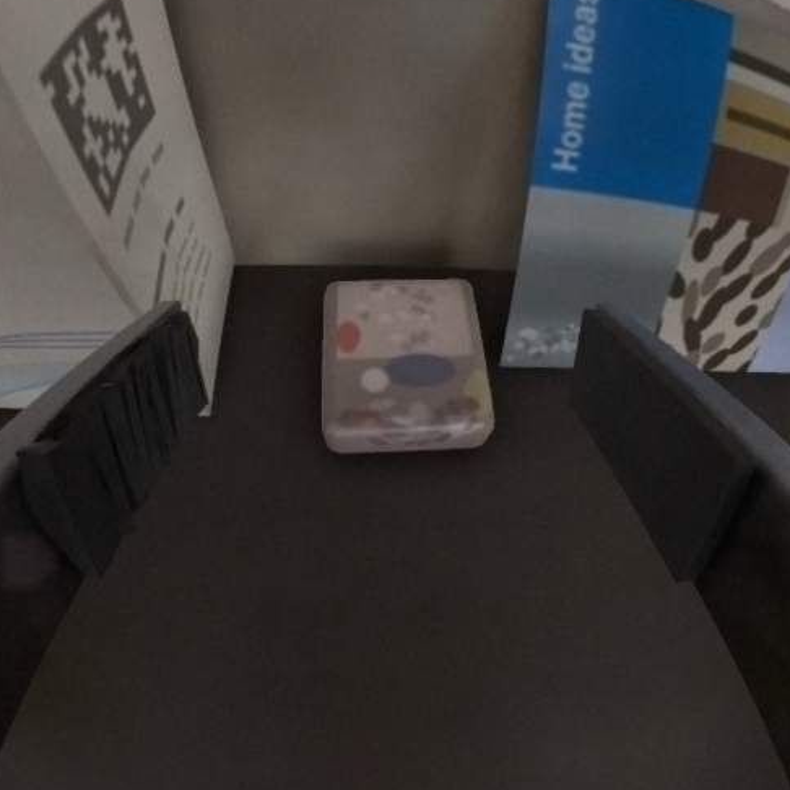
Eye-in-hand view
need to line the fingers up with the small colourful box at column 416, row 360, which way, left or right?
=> Right
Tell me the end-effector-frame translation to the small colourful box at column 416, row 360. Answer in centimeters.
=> Right by 1.0 cm, down by 3.0 cm, forward by 6.3 cm
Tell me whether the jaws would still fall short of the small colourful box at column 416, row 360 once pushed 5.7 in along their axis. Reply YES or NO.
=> NO
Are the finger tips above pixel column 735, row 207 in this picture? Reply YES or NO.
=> NO
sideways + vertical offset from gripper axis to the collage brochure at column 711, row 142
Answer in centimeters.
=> Right by 10.3 cm, up by 4.8 cm
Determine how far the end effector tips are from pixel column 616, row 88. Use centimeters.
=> 10.4 cm
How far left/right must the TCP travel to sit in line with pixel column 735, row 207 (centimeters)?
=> Right by 12.1 cm
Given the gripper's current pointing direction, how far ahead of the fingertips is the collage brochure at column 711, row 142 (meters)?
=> 0.059 m
